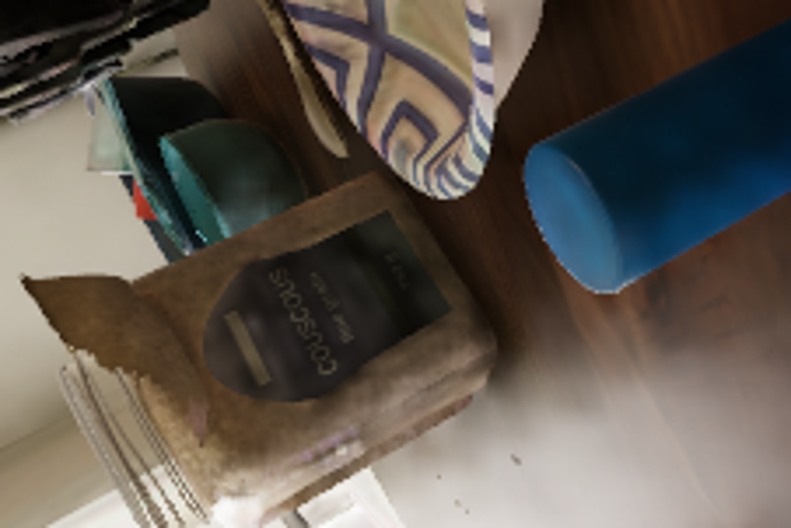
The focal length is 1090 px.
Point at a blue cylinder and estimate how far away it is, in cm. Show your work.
Position in the image: (687, 141)
Endpoints: (667, 81), (738, 221)
Apparent span = sqrt((738 - 667)^2 + (221 - 81)^2) = 157 px
Real span ≈ 2.8 cm
Depth = focal length * real span / apparent span = 1090 * 2.8 / 157 = 19.4 cm
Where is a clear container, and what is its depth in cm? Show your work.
Position in the image: (341, 386)
Endpoints: (98, 458), (451, 263)
Apparent span = sqrt((451 - 98)^2 + (458 - 263)^2) = 403 px
Real span ≈ 15.2 cm
Depth = focal length * real span / apparent span = 1090 * 15.2 / 403 = 41.1 cm
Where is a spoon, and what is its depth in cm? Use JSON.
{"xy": [320, 113], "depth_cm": 50.8}
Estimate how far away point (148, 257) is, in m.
2.120
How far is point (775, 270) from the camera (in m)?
0.254
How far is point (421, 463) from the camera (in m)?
0.695
